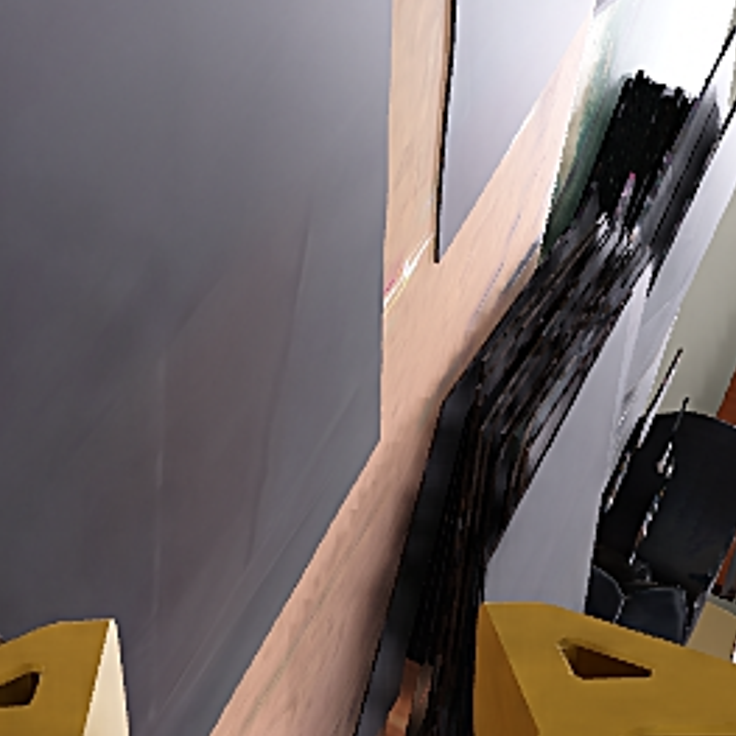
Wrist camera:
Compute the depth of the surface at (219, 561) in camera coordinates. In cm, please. 27.8 centimetres
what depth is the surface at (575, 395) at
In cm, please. 45.3 centimetres
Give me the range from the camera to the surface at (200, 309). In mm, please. 210 millimetres
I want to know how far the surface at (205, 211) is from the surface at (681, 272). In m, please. 0.529 metres
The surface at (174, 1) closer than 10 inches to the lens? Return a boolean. true
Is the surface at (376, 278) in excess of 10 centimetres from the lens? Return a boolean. true
